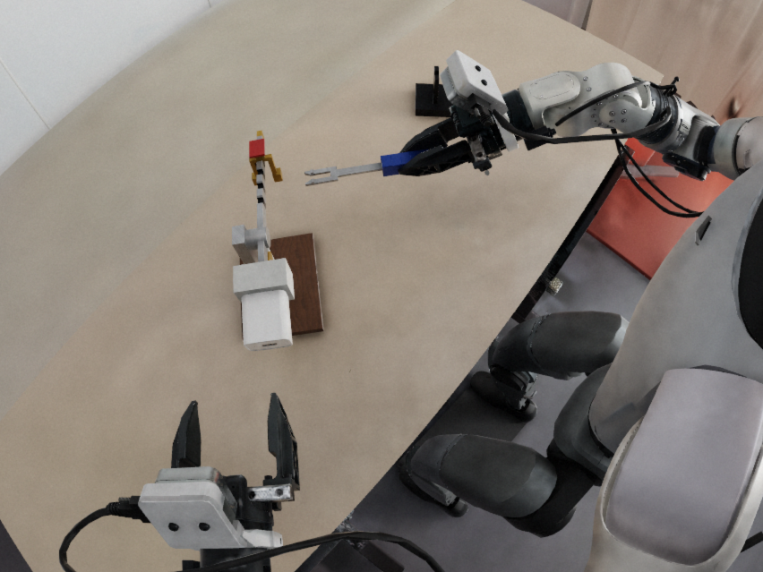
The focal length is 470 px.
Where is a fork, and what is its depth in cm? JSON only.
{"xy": [388, 166], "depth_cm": 47.1}
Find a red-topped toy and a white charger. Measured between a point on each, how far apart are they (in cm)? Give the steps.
Red-topped toy: pixel (254, 154), depth ≈ 45.3 cm
White charger: pixel (267, 308), depth ≈ 38.6 cm
Gap across the image ≈ 14.8 cm
Depth gap = 45.3 − 38.6 = 6.7 cm
Straight-line distance = √(gap across the image² + depth gap²) = √(14.8² + 6.7²) = 16.2 cm
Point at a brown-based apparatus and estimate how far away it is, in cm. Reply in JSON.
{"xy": [278, 260], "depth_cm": 40.2}
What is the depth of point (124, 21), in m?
0.729
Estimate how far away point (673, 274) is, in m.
0.251
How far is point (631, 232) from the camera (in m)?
1.413
